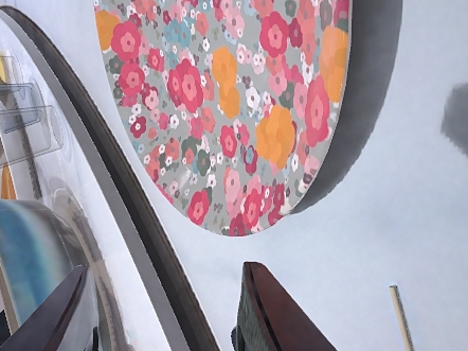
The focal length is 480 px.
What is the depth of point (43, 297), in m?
0.39
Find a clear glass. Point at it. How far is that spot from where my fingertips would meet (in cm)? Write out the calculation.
Where the fingertips would meet: at (164, 290), depth ≈ 9.9 cm
Clear glass: at (3, 150), depth ≈ 41.1 cm
Ahead = object depth - fingertip depth = 41.1 - 9.9 = 31.2 cm
Right of the fingertips ≈ -13.8 cm
Down from the fingertips ≈ -3.2 cm
Total distance = sqrt(ahead^2 + right^2 + down^2) = sqrt(31.2^2 + (-13.8)^2 + (-3.2)^2) = 34.3 cm
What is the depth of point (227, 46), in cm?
22.1
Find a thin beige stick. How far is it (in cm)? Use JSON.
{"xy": [406, 334], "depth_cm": 17.1}
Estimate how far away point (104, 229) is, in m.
0.39
